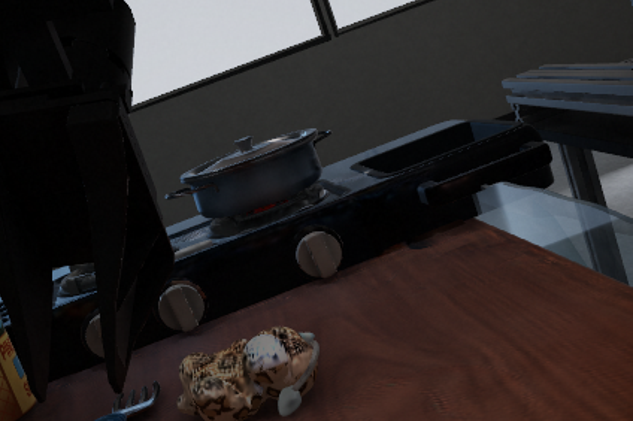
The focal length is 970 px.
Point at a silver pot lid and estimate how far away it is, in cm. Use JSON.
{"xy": [253, 154], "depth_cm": 64.5}
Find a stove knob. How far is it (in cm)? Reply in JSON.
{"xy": [188, 314], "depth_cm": 60.3}
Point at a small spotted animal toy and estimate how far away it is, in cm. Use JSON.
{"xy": [217, 391], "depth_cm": 40.7}
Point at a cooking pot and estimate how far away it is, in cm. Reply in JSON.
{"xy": [275, 167], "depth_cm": 62.9}
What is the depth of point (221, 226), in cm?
65.1
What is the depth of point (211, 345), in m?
0.567
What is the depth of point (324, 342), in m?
0.498
